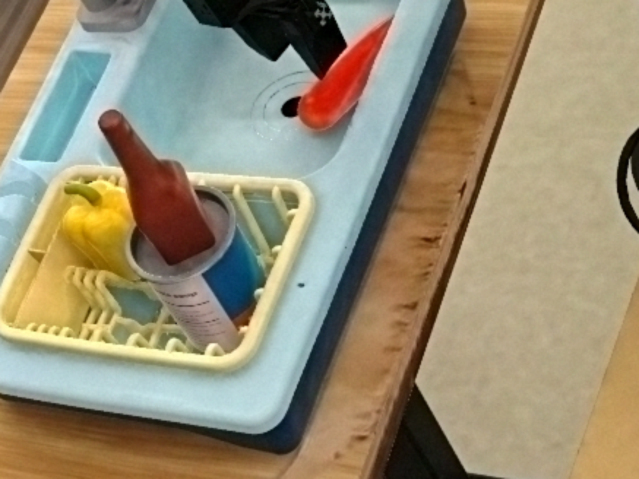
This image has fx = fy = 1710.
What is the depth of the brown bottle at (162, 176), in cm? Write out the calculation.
Actual size ≈ 3.4 cm
Edges: (127, 195), (182, 166)
Size in the image = √((182 - 127)² + (195 - 166)²) = 62 px
Depth = focal length · actual size / size in the image = 1710 · 3.4 / 62 = 93.8 cm
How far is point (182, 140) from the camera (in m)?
1.144
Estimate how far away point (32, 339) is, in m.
1.000
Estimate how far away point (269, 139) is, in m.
1.109
